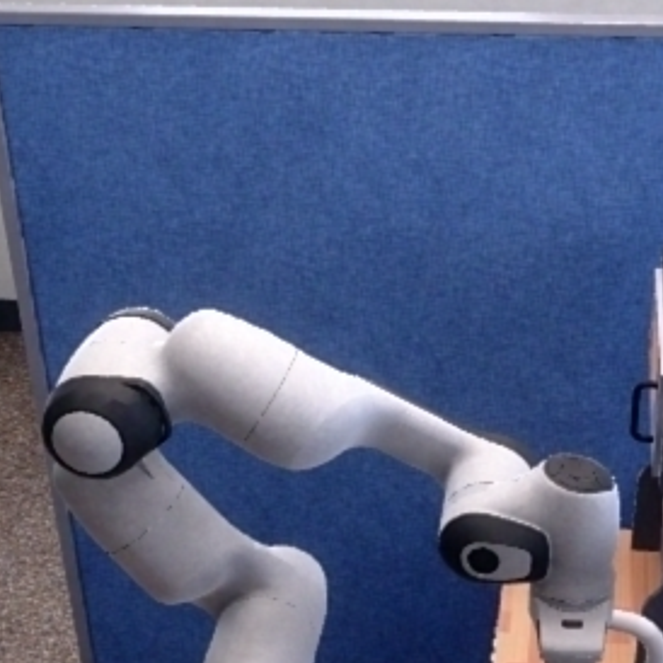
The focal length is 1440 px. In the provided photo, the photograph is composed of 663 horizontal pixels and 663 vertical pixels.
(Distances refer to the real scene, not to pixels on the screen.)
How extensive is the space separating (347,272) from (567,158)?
1.247ft

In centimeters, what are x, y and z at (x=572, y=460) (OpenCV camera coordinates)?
(23.7, 12.7, 139.9)

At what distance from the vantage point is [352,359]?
90.23 inches

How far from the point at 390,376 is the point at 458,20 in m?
0.574

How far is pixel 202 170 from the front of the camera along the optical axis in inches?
86.30

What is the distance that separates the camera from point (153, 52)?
2123mm

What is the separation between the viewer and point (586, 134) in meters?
2.063

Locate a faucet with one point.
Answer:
(630,623)

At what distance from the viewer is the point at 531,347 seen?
2228 millimetres

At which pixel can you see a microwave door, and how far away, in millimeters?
(656, 412), 1794 millimeters

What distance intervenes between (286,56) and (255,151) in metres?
0.151

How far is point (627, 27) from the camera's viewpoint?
1982 mm

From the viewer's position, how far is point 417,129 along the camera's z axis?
210.4 cm

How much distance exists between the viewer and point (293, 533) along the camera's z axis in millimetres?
2465

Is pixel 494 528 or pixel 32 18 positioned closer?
pixel 494 528

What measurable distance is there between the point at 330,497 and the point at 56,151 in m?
0.710

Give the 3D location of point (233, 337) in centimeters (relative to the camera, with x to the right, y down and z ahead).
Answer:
(-9.2, 0.6, 136.7)
